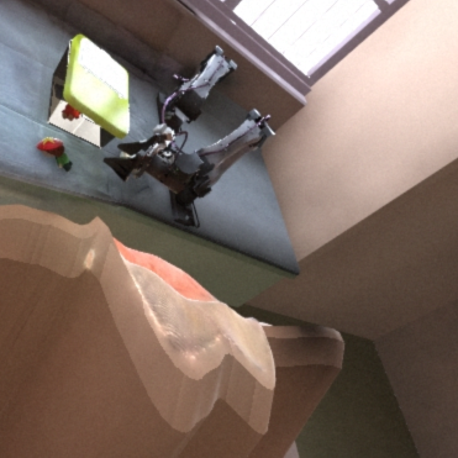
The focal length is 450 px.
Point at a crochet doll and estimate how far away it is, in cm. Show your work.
Location: (54, 148)
Opposite edges: (43, 139), (72, 163)
Size in the image = √((72 - 43)² + (163 - 139)²) = 38 px
Actual size ≈ 10.2 cm
Depth = focal length · actual size / size in the image = 450 · 10.2 / 38 = 120.8 cm
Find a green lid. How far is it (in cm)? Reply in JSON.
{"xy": [88, 89], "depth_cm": 127.1}
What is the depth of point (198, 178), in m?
1.23
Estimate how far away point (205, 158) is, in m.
1.23
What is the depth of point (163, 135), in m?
1.13
